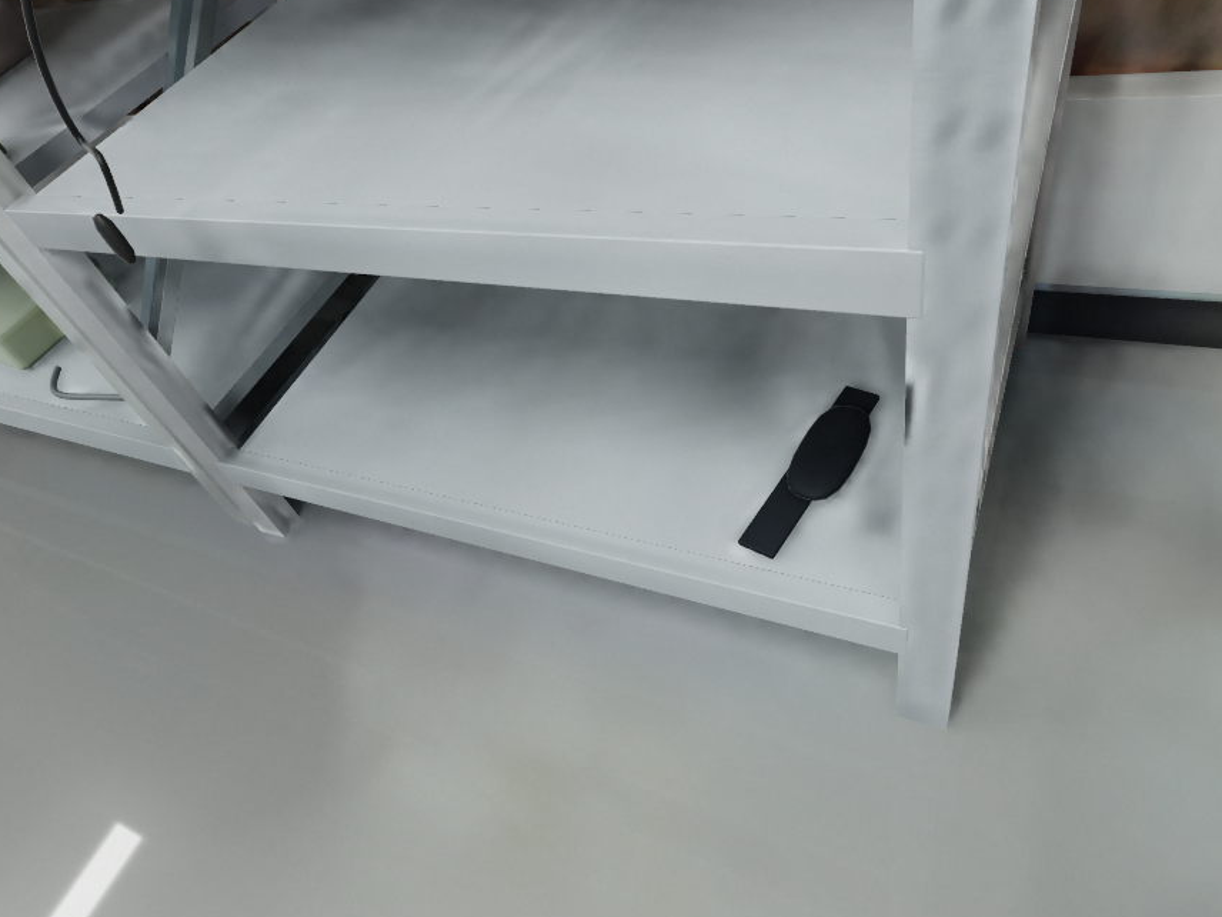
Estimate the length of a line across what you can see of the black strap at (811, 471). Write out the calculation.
True size ≈ 5.9 cm
Endpoints: (792, 459), (840, 489)
Size in the image = √((840 − 792)² + (489 − 459)²) = 57 px
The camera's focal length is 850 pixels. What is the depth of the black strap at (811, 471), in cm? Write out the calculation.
Distance = focal length × true size ÷ size in the image = 850 × 5.9 ÷ 57 = 88.0 cm
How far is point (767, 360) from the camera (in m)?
1.040
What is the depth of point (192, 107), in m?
0.964
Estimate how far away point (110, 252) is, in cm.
88.0
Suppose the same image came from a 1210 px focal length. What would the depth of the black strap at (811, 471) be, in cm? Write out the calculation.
Distance = focal length × true size ÷ size in the image = 1210 × 5.9 ÷ 57 = 125.2 cm
